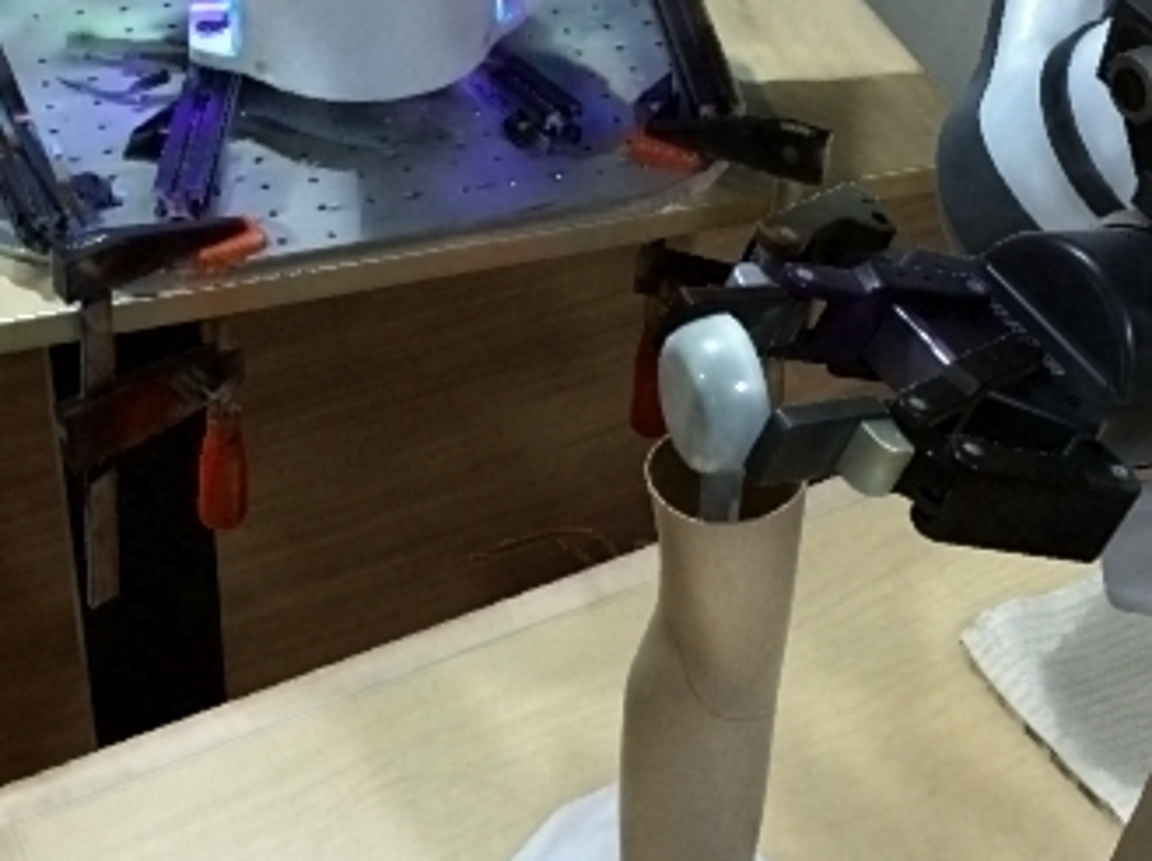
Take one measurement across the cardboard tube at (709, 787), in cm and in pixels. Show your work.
Actual size ≈ 4.3 cm
Opposite edges: (619, 778), (766, 794)
Size in pixels = sqrt((766 - 619)^2 + (794 - 778)^2) = 148 px
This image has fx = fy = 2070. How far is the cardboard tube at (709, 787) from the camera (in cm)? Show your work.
Distance = focal length * actual size / size in pixels = 2070 * 4.3 / 148 = 60.1 cm
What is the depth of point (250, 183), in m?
1.086
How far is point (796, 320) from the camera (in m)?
0.576
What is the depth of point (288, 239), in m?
1.048
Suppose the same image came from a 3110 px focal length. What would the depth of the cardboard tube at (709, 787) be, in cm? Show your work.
Distance = focal length * actual size / size in pixels = 3110 * 4.3 / 148 = 90.4 cm
